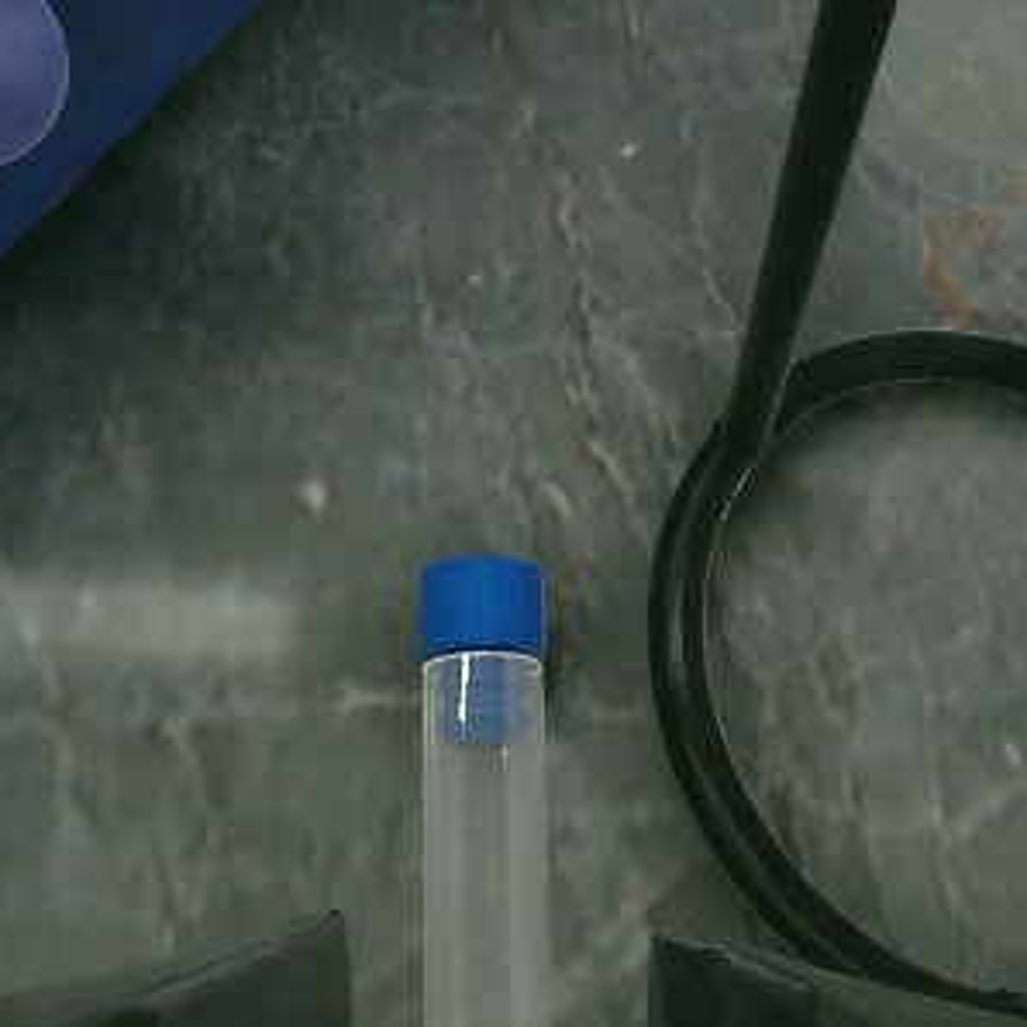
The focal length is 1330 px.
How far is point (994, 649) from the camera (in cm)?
15.5
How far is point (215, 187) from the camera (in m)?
0.16
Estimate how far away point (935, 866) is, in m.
0.14
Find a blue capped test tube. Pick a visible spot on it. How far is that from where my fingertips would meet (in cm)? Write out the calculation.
Where the fingertips would meet: pixel (492, 881), depth ≈ 10.0 cm
Blue capped test tube: pixel (511, 977), depth ≈ 11.8 cm
Forward = object depth - fingertip depth = 11.8 - 10.0 = 1.8 cm
Right of the fingertips ≈ 0.1 cm
Down from the fingertips ≈ 1.4 cm
Total distance = √(forward² + right² + down²) = √(1.8² + 0.1² + 1.4²) = 2.3 cm
